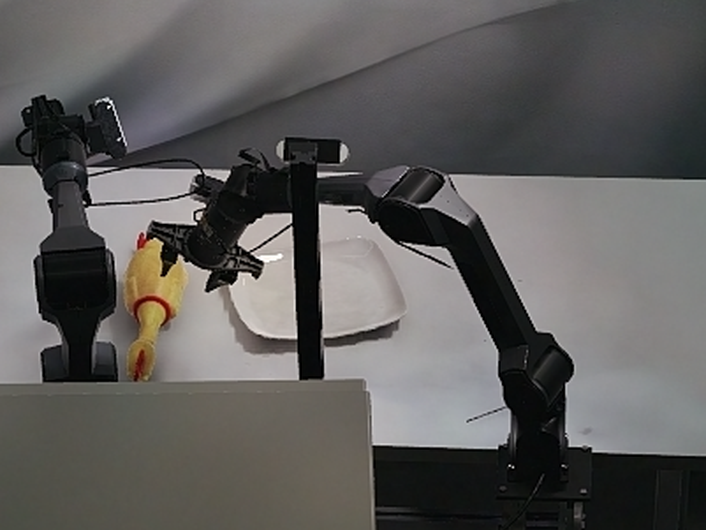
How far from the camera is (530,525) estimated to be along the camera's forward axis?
3.932 metres

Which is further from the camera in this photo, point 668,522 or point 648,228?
point 668,522

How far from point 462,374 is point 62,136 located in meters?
0.712

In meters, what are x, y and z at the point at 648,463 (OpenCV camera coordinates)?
(0.393, 0.264, 4.027)

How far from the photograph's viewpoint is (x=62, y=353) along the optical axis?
388.0cm

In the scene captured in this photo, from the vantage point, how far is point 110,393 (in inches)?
85.27

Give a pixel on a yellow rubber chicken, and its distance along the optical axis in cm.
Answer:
(148,309), 421.9 cm

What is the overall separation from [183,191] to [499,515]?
0.885 meters

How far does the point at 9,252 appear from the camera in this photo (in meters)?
4.435

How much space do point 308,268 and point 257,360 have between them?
1.512 ft

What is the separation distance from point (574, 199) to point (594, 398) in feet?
1.683

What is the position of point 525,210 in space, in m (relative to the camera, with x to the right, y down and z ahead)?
(0.258, -0.082, 4.530)

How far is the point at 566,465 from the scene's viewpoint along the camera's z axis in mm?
3939

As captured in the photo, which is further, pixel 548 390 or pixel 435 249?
pixel 435 249

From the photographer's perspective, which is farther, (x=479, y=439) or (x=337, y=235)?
(x=337, y=235)

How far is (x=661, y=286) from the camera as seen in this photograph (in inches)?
171.57

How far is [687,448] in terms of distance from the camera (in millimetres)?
4031

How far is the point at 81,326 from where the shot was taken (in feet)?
12.100
